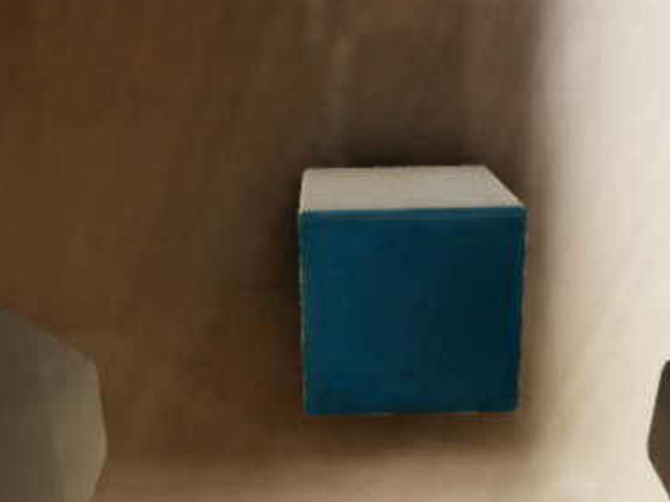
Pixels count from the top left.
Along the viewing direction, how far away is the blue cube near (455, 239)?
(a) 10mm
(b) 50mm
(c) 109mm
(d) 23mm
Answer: (c)
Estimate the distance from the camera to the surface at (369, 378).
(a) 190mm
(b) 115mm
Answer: (b)
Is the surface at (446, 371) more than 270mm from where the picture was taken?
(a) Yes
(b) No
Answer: (b)
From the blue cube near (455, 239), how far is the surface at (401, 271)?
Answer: 8mm
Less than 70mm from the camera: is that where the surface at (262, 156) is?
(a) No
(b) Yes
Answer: (a)
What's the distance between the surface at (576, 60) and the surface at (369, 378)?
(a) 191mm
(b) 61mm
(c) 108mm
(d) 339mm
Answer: (b)
